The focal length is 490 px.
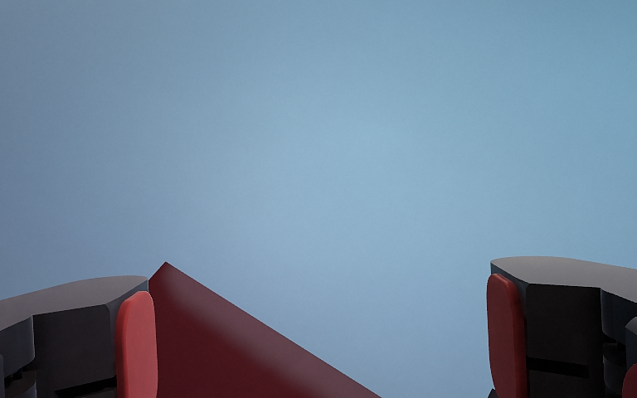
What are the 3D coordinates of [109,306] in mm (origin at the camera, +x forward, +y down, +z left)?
(116, 25, 49)

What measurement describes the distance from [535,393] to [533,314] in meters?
0.02

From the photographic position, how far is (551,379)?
0.11 metres

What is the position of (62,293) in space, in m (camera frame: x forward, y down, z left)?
(0.133, 0.025, 0.069)

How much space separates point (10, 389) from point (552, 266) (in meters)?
0.13

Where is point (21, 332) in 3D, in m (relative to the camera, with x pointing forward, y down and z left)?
(0.095, 0.026, 0.057)

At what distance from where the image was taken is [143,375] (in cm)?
13.2

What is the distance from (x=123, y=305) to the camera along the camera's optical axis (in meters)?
0.12

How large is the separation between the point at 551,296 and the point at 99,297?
109 millimetres

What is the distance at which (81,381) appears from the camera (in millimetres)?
112

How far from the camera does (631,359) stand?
0.07 meters

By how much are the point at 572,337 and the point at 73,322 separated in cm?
11.2

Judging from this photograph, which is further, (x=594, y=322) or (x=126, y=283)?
(x=126, y=283)

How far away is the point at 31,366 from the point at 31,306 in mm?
16

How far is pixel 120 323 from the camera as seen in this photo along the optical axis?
0.12m

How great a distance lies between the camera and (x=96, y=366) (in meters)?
0.11

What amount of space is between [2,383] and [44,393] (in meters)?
0.04

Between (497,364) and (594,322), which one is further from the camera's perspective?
(497,364)

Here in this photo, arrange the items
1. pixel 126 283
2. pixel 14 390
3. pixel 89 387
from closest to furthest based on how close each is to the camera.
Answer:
pixel 14 390 < pixel 89 387 < pixel 126 283

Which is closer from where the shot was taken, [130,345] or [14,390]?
[14,390]

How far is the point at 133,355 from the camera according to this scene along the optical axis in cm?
12.4

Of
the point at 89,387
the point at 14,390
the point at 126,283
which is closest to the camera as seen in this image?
the point at 14,390

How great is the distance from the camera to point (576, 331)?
0.11 metres
